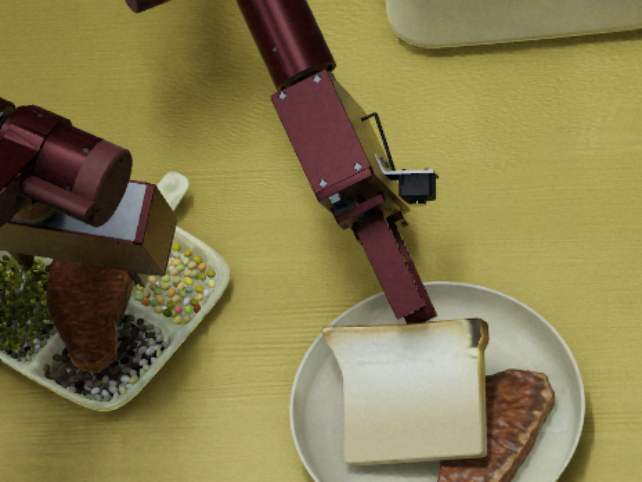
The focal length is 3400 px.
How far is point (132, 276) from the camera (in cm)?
244.3
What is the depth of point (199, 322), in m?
2.484
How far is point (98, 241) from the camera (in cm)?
230.8
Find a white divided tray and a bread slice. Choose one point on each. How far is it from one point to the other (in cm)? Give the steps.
White divided tray: pixel (144, 312), depth ≈ 248.7 cm
Bread slice: pixel (413, 406), depth ≈ 241.2 cm
Gap in the image plane ≈ 21.0 cm
Depth gap = 248.7 - 241.2 = 7.5 cm
Total distance = sqrt(gap in the image plane^2 + depth gap^2) = sqrt(21.0^2 + 7.5^2) = 22.3 cm
